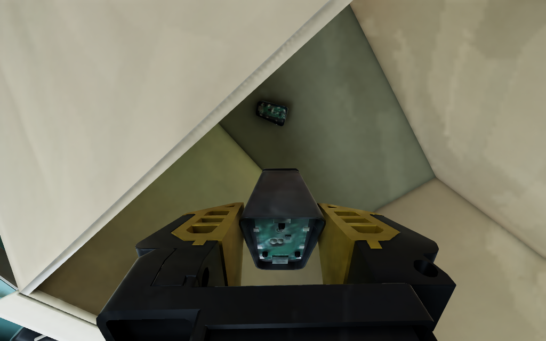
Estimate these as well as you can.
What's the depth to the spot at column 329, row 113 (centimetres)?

49.6

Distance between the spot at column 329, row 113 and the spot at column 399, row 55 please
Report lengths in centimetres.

16.8

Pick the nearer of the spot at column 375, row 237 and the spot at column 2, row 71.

spot at column 375, row 237

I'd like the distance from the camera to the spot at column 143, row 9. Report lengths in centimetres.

8.3

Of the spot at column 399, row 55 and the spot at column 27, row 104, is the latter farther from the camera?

no

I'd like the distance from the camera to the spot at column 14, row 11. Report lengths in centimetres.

11.5

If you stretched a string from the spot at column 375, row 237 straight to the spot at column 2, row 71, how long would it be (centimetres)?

20.2

